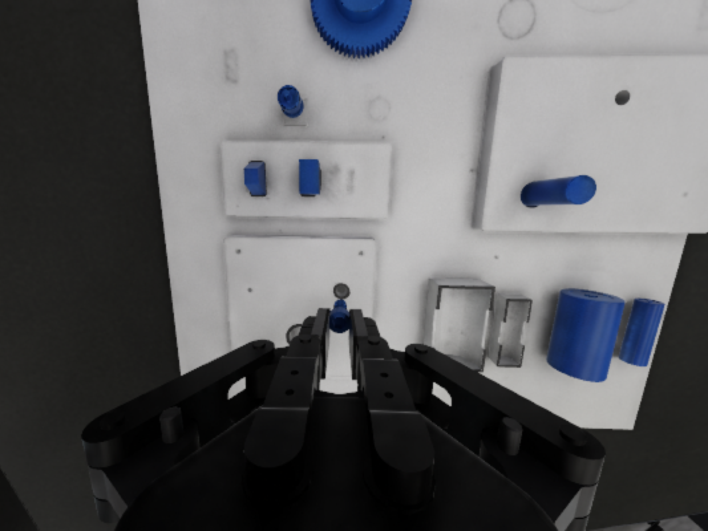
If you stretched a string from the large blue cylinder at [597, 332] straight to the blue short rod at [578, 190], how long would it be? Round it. Approx. 10 cm.
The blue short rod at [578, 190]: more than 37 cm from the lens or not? No.
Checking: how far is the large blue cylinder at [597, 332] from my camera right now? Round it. Approx. 19 cm.
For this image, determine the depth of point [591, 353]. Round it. Approx. 20 cm.
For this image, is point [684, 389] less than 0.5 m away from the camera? Yes.
